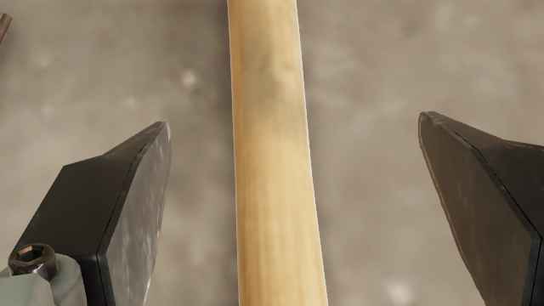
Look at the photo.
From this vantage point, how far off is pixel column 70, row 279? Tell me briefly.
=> Pixel column 70, row 279 sits about 2.9 in away.
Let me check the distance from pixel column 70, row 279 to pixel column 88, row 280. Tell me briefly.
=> About 0.3 in, straight-line.
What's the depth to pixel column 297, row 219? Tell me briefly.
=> Looks like 7.7 in.
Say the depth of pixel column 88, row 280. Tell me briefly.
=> Somewhere near 3.2 in.
